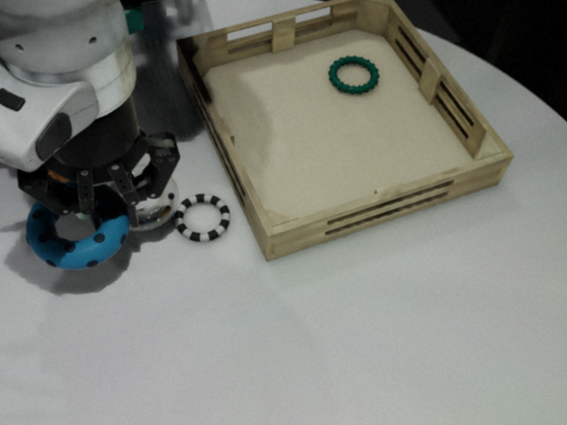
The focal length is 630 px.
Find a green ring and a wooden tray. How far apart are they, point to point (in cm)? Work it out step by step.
Green ring: at (334, 82), depth ≈ 78.7 cm
Wooden tray: at (328, 162), depth ≈ 73.1 cm
Difference in the image plane ≈ 10.6 cm
Depth difference = 78.7 − 73.1 = 5.6 cm
Distance = √(difference in the image plane² + depth difference²) = √(10.6² + 5.6²) = 12.0 cm
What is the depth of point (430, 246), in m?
0.67
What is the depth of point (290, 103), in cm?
78.0
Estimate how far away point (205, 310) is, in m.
0.64
